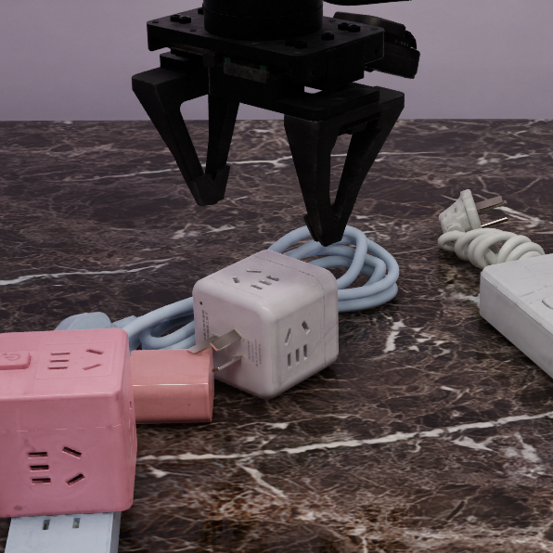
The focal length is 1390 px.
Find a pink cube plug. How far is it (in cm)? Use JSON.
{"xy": [39, 440], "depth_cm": 57.1}
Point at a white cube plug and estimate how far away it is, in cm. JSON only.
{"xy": [256, 341], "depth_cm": 71.0}
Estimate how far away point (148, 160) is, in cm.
105.5
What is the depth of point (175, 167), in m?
1.041
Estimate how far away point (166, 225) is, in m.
0.942
